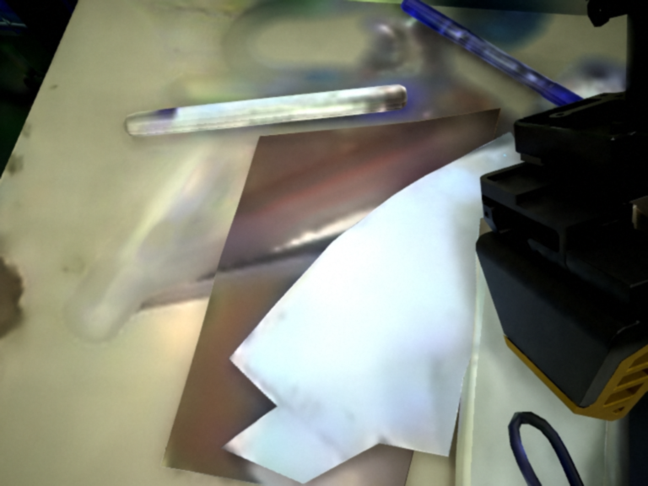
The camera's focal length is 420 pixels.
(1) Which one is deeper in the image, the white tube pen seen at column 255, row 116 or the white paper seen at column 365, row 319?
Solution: white tube pen
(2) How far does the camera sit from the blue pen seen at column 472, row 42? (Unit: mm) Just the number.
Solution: 248
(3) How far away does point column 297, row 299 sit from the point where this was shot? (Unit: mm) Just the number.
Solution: 199
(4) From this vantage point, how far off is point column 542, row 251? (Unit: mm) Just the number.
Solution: 118
